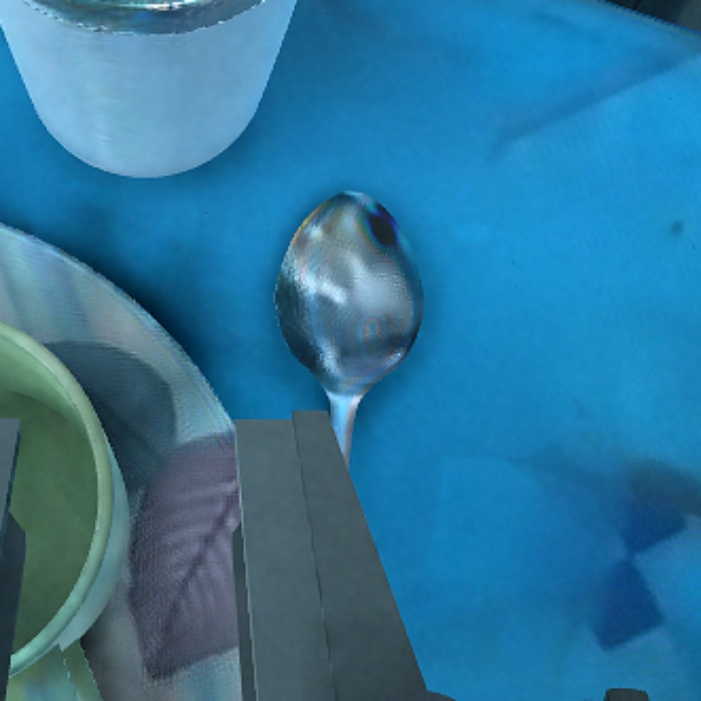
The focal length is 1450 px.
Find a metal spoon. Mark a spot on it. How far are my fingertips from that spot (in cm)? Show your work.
Where the fingertips would meet: at (128, 490), depth ≈ 19.3 cm
Metal spoon: at (365, 280), depth ≈ 41.2 cm
Forward = object depth - fingertip depth = 41.2 - 19.3 = 21.9 cm
Right of the fingertips ≈ 6.2 cm
Down from the fingertips ≈ -2.2 cm
Straight-line distance = √(forward² + right² + down²) = √(21.9² + 6.2² + (-2.2)²) = 22.9 cm
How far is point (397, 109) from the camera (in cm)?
42.8
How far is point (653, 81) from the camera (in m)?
0.431
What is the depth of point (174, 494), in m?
0.386
